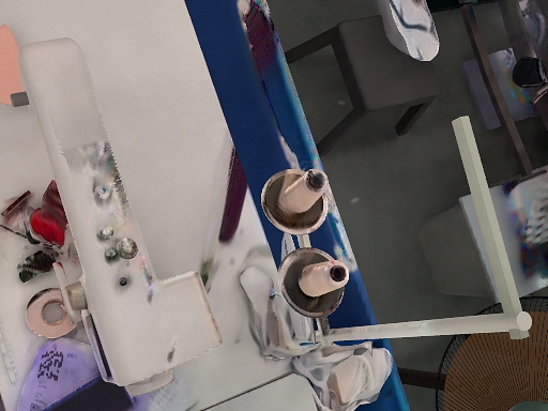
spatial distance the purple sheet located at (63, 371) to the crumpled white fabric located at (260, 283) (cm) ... 38
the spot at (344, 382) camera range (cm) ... 126
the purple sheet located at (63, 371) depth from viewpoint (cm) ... 109
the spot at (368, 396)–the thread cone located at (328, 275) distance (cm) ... 45
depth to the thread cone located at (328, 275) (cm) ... 97
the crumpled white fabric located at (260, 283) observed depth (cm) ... 123
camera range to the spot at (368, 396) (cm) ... 130
